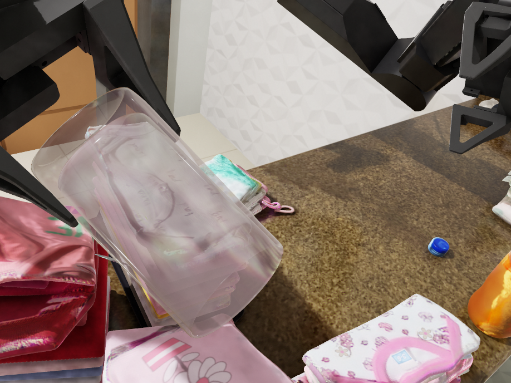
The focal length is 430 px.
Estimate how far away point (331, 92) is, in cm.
183.1
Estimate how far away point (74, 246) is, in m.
0.422
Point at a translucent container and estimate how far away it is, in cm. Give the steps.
Position in the image: (182, 261)
Endpoints: (70, 117), (247, 304)
Size in pixels = √((247 - 70)² + (304 - 117)²) = 257 px
True size ≈ 12.2 cm
Depth = focal length · true size / size in pixels = 430 · 12.2 / 257 = 20.4 cm
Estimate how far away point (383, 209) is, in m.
0.850
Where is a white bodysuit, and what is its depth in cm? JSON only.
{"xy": [374, 364], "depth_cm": 47.1}
